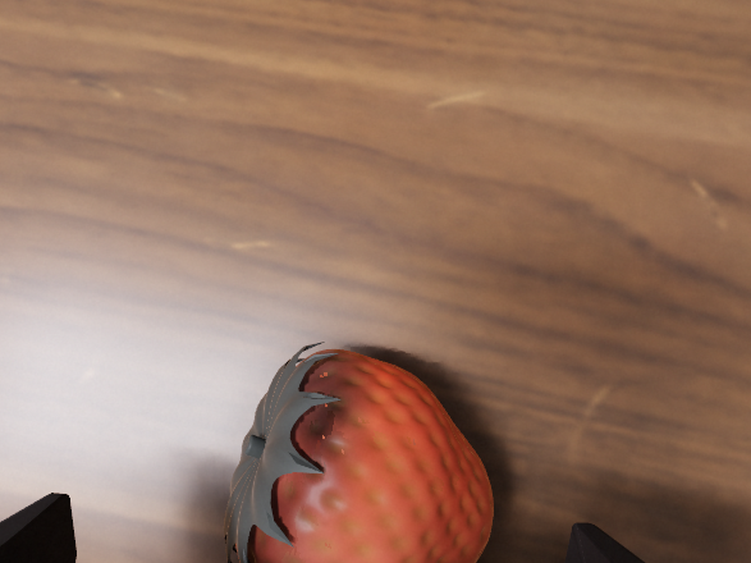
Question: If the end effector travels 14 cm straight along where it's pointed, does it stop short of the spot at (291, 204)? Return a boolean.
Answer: false

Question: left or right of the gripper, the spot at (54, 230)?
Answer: left

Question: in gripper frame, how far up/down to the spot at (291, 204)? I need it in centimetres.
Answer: up by 4

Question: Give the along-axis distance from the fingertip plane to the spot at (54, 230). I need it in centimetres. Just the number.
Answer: 6

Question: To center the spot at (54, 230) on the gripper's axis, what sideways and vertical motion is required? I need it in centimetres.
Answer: left by 6, then up by 3

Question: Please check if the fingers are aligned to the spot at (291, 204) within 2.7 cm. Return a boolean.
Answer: false

